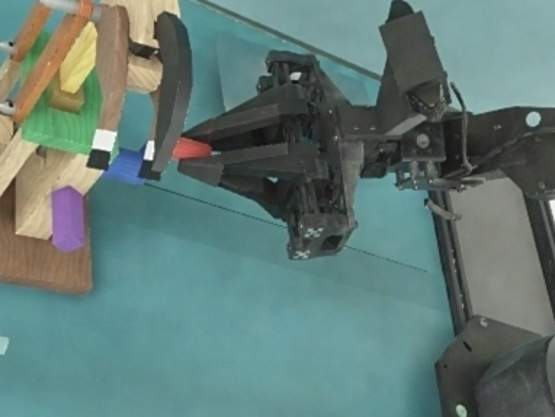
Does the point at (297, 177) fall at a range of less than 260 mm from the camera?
No

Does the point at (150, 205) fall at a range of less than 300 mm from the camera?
No

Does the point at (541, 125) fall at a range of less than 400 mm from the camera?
No

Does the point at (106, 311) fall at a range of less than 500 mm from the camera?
No

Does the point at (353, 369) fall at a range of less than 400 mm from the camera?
No

